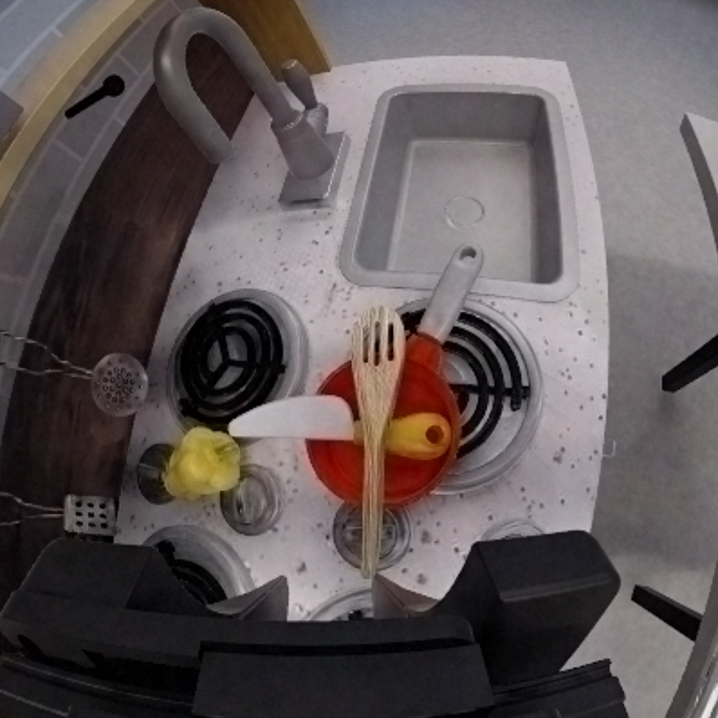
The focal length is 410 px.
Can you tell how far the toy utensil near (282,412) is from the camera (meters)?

Looks like 0.234 meters.

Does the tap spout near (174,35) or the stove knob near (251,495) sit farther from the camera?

The more distant is the stove knob.

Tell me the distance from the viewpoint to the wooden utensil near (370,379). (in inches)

I'd estimate 9.0 inches.

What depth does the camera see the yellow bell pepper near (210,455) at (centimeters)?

25.1 centimeters.

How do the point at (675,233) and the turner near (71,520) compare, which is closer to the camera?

I'd say the turner near (71,520).

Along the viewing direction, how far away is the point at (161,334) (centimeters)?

Approximately 35.8 centimeters.

